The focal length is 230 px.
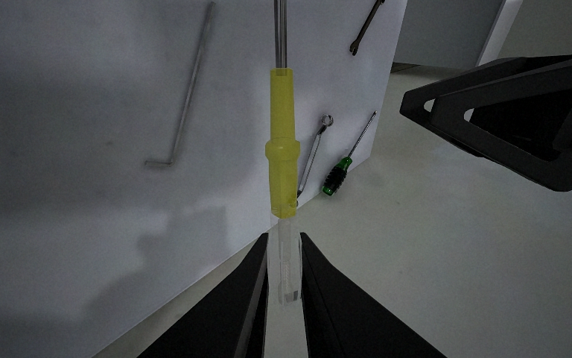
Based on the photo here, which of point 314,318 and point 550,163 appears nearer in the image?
point 314,318

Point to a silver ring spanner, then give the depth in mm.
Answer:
(300, 190), 467 mm

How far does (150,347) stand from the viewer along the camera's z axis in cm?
4.4

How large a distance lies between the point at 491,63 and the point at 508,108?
3.3 centimetres

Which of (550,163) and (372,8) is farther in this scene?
(372,8)

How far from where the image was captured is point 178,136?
0.814 feet

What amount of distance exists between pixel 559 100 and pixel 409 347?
0.15 meters

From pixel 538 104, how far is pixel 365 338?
0.21 meters

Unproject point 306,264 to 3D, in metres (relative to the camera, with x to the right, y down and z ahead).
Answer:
(0.007, 0.031, 0.083)

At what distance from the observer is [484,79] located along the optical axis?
0.15 meters

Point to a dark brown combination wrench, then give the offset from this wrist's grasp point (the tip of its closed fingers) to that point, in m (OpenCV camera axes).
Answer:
(377, 4), offset (0.168, -0.350, 0.313)

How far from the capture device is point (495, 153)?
0.12 m

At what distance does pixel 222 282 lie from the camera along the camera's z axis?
2.61 inches

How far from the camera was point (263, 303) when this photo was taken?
0.09 m

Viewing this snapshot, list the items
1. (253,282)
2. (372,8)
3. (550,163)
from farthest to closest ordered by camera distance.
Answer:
(372,8), (550,163), (253,282)

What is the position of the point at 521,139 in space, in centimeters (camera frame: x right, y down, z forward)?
(15.2, -2.6, 15.0)

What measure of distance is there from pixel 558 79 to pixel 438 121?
49 millimetres

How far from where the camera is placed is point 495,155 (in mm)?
126

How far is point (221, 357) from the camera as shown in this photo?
0.04 meters
